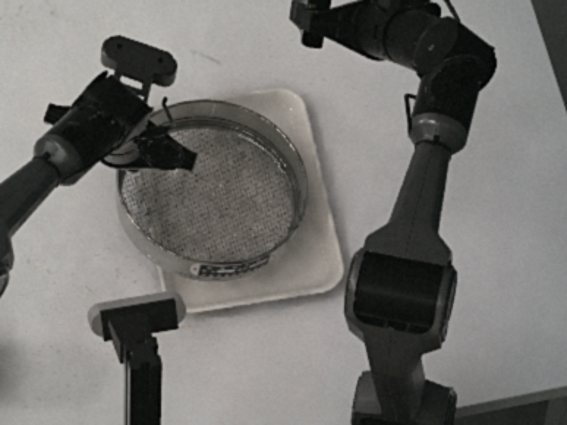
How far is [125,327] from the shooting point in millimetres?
3747

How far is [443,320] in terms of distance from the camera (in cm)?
380.1

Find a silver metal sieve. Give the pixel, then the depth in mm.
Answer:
(260, 129), 4387 mm

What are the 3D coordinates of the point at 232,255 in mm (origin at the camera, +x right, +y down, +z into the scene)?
(-54, 46, 4350)

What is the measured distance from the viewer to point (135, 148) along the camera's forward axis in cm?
419.8

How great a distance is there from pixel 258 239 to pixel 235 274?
0.081 metres

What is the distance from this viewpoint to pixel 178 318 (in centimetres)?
377.7

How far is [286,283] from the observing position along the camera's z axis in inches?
170.69

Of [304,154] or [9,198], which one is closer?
[9,198]

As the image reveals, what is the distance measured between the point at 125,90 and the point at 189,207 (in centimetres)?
31.0

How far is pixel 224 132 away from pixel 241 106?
0.144 feet

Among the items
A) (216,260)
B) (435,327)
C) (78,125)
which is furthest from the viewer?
(216,260)

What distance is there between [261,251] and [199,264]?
0.352 feet

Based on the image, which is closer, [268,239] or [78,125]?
[78,125]

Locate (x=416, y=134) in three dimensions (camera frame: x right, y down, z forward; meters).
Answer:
(0.126, -0.074, 3.877)

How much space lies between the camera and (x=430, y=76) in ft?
12.686

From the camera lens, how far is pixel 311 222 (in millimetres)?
4374

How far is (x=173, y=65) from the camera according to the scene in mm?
4223
